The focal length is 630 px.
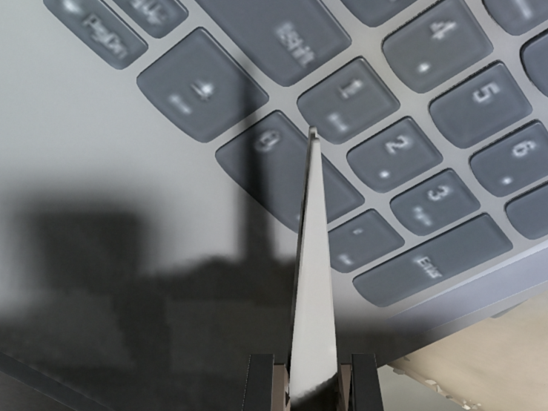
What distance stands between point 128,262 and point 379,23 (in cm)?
7.9

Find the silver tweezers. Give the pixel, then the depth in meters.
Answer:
(314, 277), 0.094 meters

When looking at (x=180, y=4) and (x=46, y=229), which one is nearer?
(x=180, y=4)

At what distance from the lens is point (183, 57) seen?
11.0 centimetres

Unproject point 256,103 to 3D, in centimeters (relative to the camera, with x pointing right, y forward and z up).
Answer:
(-0.3, 11.6, 1.9)

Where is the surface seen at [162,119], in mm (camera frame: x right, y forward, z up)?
(-21, 120, 16)

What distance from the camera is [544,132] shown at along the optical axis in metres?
0.116

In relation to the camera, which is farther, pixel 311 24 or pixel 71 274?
pixel 71 274

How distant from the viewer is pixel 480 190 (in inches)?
5.05

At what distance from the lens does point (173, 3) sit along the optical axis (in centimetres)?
10.4

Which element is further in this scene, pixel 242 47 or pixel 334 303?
pixel 334 303

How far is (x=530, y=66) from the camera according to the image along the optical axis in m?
0.108

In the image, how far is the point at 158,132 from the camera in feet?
0.400

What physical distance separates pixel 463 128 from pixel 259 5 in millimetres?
44

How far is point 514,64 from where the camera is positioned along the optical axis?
0.109 metres

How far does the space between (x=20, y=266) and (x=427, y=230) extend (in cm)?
9.3

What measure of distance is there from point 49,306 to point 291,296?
0.195ft

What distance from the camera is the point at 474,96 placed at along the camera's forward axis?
112mm
